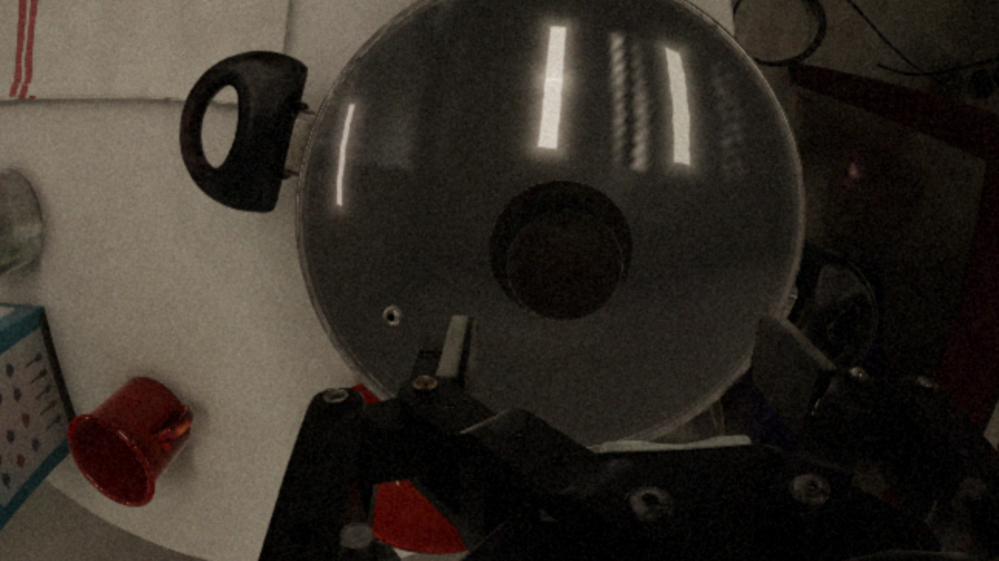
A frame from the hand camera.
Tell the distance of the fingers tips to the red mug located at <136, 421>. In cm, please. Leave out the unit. 38.7
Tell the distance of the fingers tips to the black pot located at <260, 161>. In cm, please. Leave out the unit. 18.1
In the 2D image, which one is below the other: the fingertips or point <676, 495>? point <676, 495>
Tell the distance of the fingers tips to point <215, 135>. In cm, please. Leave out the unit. 31.3
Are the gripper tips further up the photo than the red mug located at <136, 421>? yes
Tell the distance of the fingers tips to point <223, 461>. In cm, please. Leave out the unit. 41.9
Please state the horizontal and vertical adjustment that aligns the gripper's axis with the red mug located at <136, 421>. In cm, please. left: 32.2 / down: 16.2
